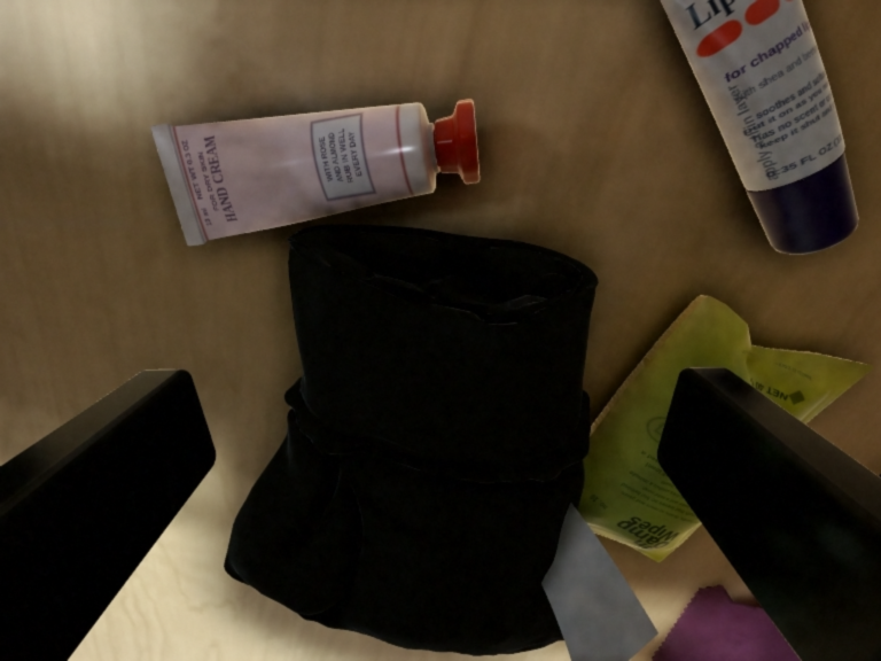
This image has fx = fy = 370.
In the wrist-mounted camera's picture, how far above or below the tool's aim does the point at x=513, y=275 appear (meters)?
About 0.019 meters up.
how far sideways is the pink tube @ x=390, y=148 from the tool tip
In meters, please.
About 0.010 meters to the left.
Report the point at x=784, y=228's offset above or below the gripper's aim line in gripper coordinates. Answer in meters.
The up/down move of the end effector in its own frame that lines it up with the point at x=784, y=228 is 0.029 meters up.
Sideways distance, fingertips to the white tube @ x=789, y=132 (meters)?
0.076 meters to the right to line up with the white tube @ x=789, y=132.
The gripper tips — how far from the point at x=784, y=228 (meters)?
Close to 0.094 meters.
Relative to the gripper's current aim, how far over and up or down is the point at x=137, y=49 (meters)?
Just 0.072 meters to the left and 0.068 meters up.
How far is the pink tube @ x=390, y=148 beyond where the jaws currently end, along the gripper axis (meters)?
About 0.019 meters, forward only.
